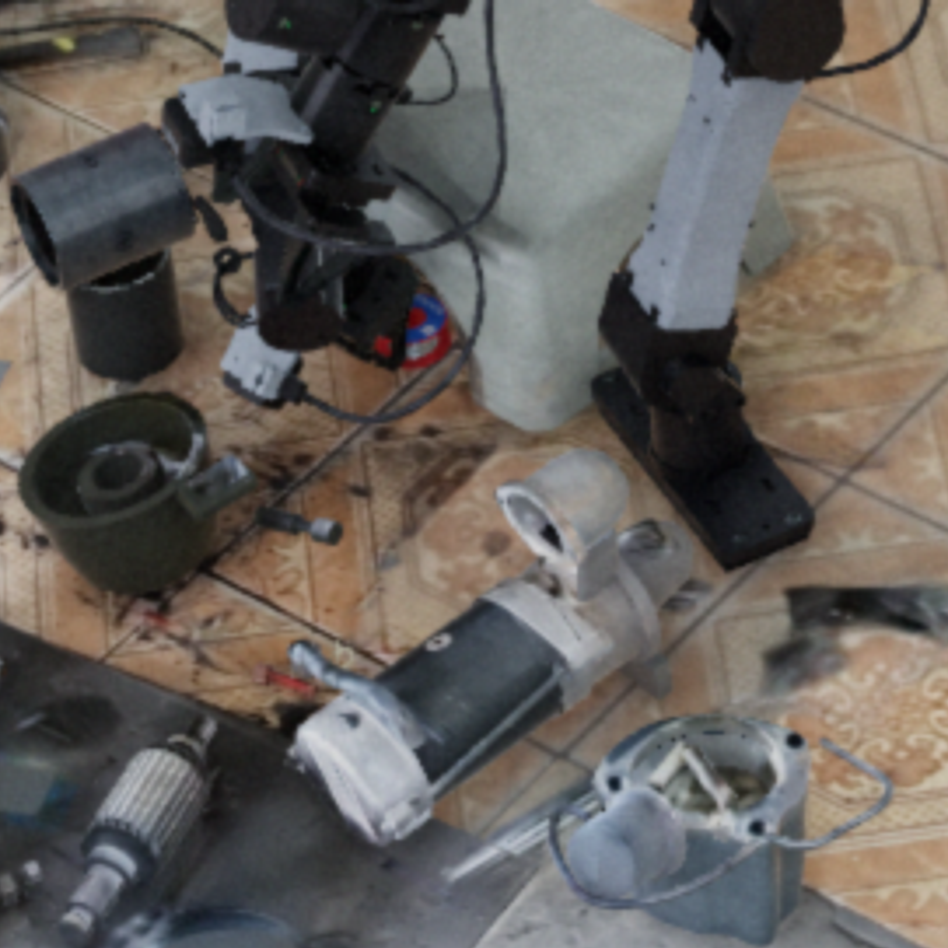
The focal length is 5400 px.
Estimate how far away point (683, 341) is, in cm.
346.9
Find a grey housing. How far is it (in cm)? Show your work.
Location: (725, 785)
Edges: (689, 930), (744, 717)
Span in pixels = √((744 − 689)² + (930 − 717)²) = 220 px
True span ≈ 13.5 cm
Distance from the camera = focal length × true span / span in pixels = 5400 × 13.5 / 220 = 331.4 cm
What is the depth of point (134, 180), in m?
3.630
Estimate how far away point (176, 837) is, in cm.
337.6
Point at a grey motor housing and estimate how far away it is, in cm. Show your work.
Location: (89, 208)
Edges: (87, 144), (136, 260)
Span in pixels = √((136 − 87)² + (260 − 144)²) = 126 px
True span ≈ 8.5 cm
Distance from the camera = focal length × true span / span in pixels = 5400 × 8.5 / 126 = 364.3 cm
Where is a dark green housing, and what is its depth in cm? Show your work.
Location: (141, 467)
Edges: (59, 553), (206, 424)
Span in pixels = √((206 − 59)² + (553 − 424)²) = 196 px
True span ≈ 12.8 cm
Distance from the camera = focal length × true span / span in pixels = 5400 × 12.8 / 196 = 352.7 cm
